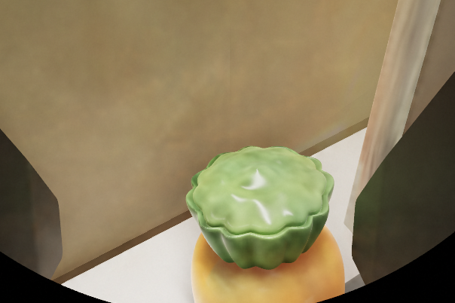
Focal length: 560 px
1. How far is point column 190, row 86 from the tool's pointing line, up or down, in the wrist camera image?
The up/down move of the end effector in its own frame that lines it up with point column 190, row 86 is 1.7 centimeters up.
2. Which is the closer one to the gripper tips, point column 233, row 275 or point column 203, row 107?
If you compare point column 233, row 275 and point column 203, row 107, the one nearest the gripper jaws is point column 233, row 275.
3. How deep is point column 190, row 86 relative to the fingertips, in the gripper's pointing direction?
The forward distance from the fingertips along the approach axis to point column 190, row 86 is 4.6 centimeters.
